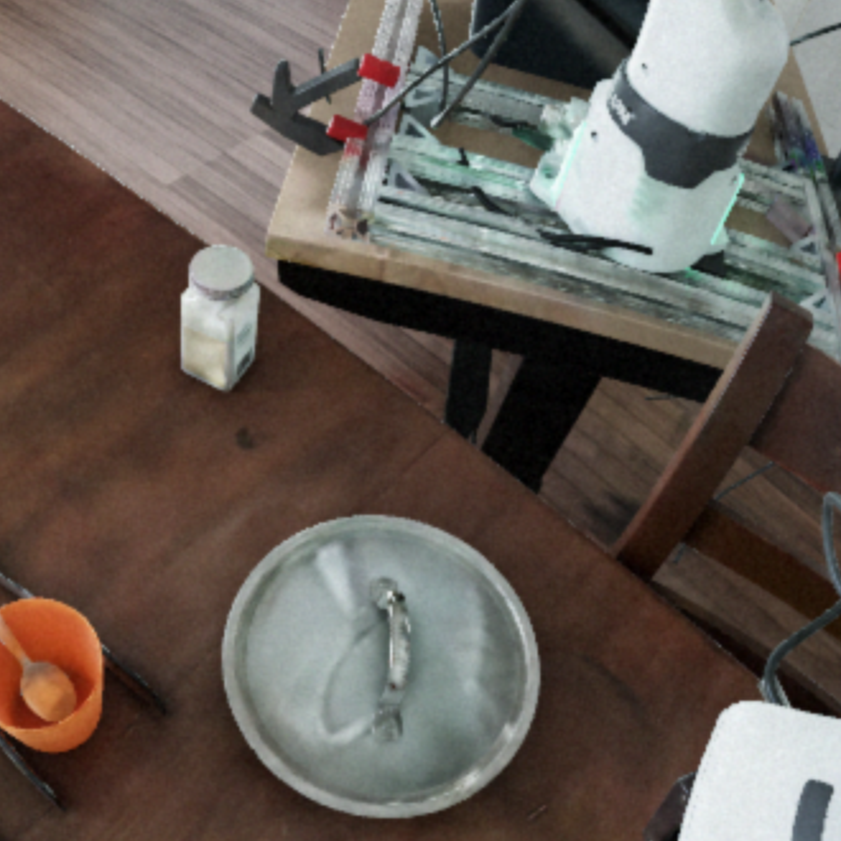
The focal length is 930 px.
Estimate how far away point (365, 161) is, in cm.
76.9
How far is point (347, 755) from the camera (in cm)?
51.6
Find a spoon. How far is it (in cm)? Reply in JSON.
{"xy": [47, 691], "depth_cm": 53.3}
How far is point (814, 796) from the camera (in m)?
0.226
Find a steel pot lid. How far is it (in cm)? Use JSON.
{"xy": [429, 694], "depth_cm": 53.6}
